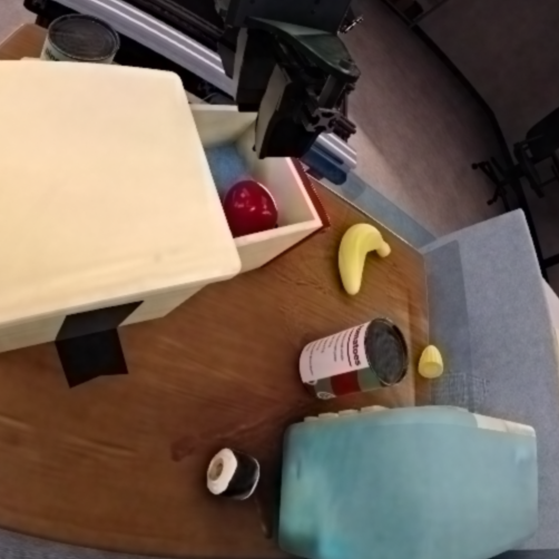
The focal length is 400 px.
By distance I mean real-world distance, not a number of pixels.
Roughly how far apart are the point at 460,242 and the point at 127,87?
0.541 metres

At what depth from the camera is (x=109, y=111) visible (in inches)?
7.73

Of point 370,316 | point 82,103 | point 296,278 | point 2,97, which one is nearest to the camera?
point 2,97

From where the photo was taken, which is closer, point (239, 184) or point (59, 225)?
point (59, 225)

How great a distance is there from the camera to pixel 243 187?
0.943ft

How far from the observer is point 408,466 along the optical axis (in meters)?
0.201

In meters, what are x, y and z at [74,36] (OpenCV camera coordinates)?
(-0.170, -0.203, 0.257)

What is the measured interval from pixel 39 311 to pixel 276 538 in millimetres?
251

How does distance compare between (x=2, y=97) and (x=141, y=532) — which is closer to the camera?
(x=2, y=97)

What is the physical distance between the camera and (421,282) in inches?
21.09

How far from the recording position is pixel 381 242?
1.506 feet

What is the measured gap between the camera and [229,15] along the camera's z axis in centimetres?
12.3

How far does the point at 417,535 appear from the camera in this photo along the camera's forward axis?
180 millimetres

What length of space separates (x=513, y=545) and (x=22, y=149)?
15.89 inches

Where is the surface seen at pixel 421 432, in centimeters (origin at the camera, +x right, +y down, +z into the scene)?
(8.2, 8.8, 20.8)

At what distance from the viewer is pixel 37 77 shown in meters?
0.173

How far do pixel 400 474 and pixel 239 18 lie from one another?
0.237 m

